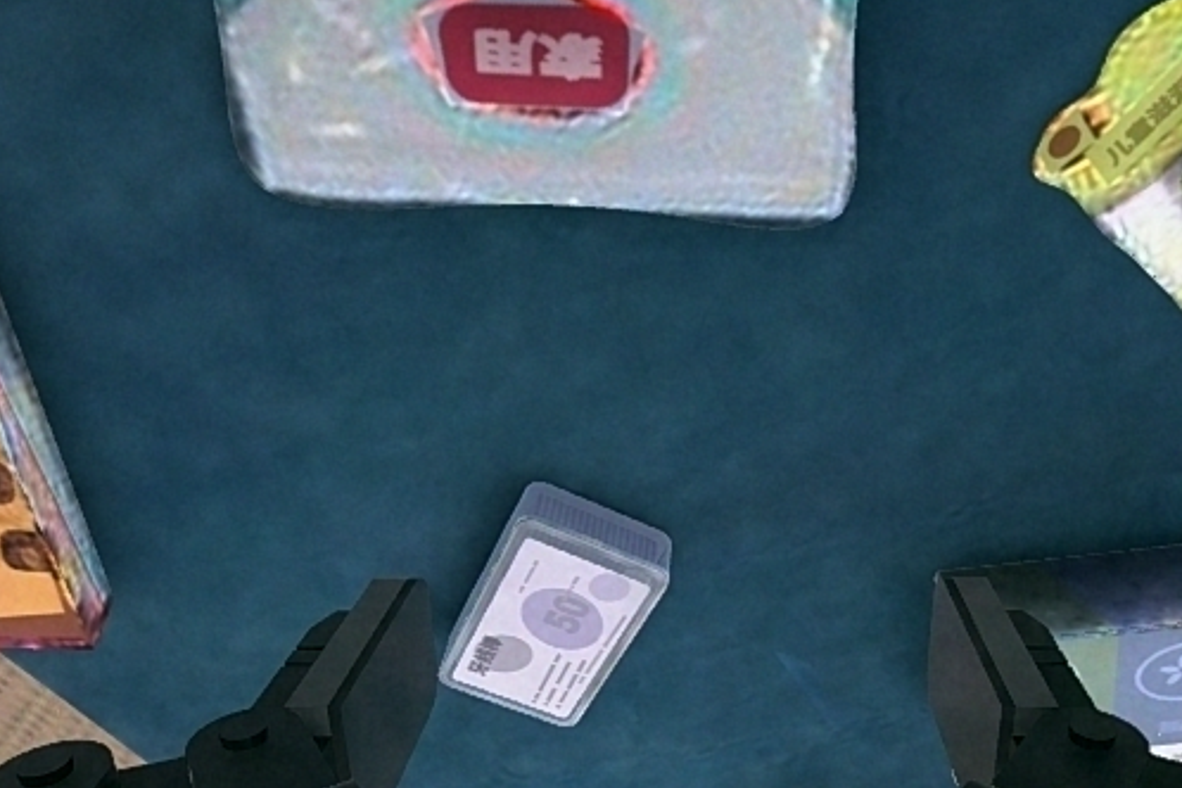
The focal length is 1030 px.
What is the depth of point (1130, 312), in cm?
32.6
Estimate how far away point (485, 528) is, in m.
0.380
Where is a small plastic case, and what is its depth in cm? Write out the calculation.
Location: (604, 577)
Endpoints: (482, 572), (628, 645)
Apparent size = √((628 − 482)² + (645 − 572)²) = 163 px
Real size ≈ 6.0 cm
Depth = focal length × real size ÷ apparent size = 1030 × 6.0 ÷ 163 = 37.9 cm
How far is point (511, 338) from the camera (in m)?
0.335
